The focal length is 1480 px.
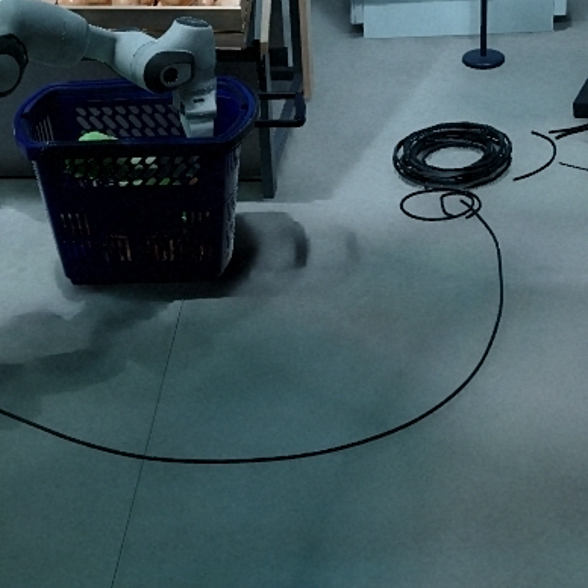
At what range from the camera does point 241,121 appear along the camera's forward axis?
9.593 feet

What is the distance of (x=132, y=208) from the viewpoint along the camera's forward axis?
2965 mm

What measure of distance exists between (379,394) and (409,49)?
65.73 inches

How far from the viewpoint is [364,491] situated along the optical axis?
2.463 m

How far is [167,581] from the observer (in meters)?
2.303

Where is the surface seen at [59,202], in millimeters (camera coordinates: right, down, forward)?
(-467, -183, 2957)

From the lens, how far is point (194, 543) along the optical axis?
7.794 feet

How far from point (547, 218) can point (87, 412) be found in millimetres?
1141

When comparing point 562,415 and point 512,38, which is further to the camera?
point 512,38

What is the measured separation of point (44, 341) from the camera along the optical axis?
9.558 ft

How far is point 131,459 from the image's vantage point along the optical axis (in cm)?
257.2

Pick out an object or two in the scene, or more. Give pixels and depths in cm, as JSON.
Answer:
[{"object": "blue basket", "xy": [141, 214], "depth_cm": 297.4}]

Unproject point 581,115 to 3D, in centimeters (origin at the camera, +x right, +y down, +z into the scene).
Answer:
(71.4, -44.3, 366.0)

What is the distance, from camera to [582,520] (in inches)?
93.33

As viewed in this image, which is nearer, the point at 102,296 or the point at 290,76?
the point at 102,296

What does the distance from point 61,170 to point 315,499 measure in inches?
35.11

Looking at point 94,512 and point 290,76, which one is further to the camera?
point 290,76

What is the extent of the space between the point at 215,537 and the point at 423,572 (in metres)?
0.342
